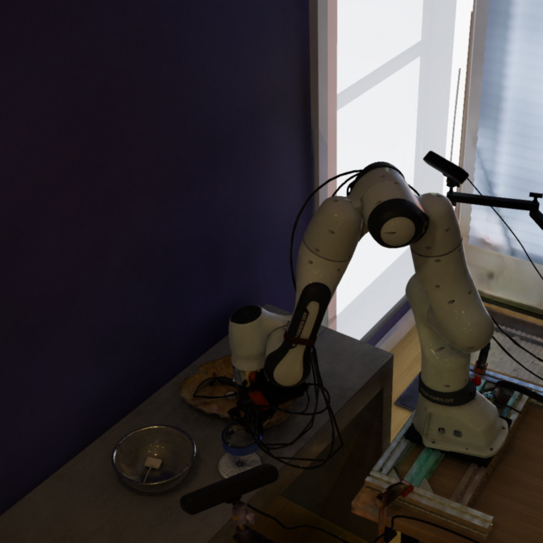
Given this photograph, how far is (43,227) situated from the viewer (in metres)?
2.01

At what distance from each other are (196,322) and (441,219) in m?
0.96

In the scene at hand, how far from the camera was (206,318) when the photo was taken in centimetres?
264.0

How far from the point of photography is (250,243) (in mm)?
2719

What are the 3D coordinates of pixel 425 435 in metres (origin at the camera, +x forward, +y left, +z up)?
(2.190, -0.363, -0.386)

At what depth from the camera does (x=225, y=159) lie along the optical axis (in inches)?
98.09

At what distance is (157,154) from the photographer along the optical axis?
7.389 ft

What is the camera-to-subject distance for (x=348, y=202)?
1.86 metres

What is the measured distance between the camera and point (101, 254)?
2190mm

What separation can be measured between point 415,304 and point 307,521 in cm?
126.1

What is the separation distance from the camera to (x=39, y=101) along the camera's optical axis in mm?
1894

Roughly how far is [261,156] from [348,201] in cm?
81.2

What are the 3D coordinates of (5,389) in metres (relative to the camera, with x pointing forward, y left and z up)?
(2.055, 0.588, -0.261)

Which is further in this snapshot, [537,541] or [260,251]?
[260,251]

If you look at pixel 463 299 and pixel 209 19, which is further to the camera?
pixel 209 19

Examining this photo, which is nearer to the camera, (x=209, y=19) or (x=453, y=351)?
(x=453, y=351)

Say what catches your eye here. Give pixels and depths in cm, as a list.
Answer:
- black sunglasses (210, 379): 244.3 cm
- silver metal bowl (137, 448): 227.2 cm
- blue tape (245, 449): 216.3 cm

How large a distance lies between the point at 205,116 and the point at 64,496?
0.99 metres
